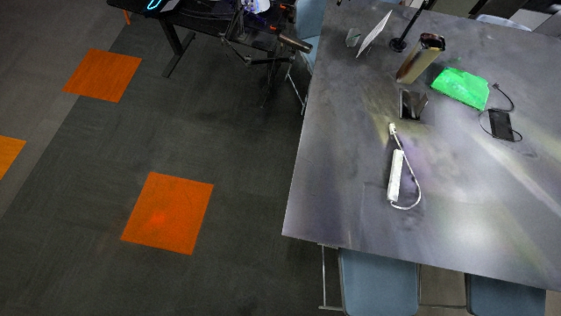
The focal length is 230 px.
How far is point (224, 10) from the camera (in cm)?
160.6
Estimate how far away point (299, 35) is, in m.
2.042
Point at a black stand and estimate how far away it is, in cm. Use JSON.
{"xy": [395, 44], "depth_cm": 160.7}
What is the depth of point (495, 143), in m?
1.390
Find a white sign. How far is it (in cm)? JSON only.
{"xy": [368, 42], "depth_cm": 143.8}
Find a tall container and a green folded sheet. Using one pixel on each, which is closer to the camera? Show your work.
Tall container: pixel (429, 40), depth: about 125.8 cm
Green folded sheet: pixel (461, 84), depth: about 151.8 cm
Depths: 125.8 < 151.8
Closer: tall container
